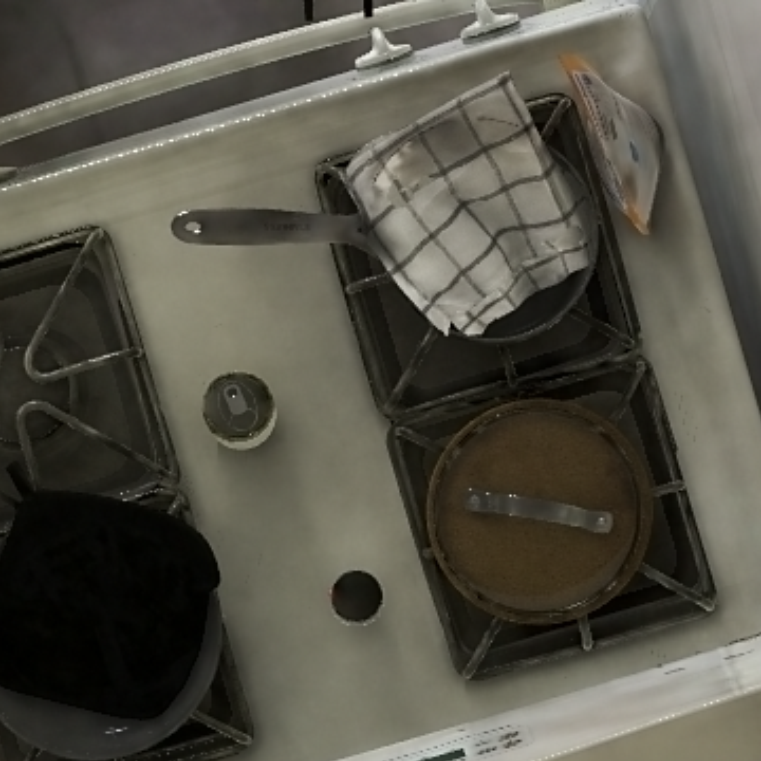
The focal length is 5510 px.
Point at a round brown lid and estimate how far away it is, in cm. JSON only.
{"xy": [548, 533], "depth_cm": 439.0}
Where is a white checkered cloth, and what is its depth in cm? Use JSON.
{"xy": [468, 180], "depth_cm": 432.7}
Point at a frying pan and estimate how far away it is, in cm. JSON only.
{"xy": [83, 738], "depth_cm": 440.7}
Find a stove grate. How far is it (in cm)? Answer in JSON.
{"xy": [637, 360], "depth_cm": 444.7}
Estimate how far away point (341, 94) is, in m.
4.45
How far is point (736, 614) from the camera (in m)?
4.45
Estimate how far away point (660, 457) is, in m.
4.47
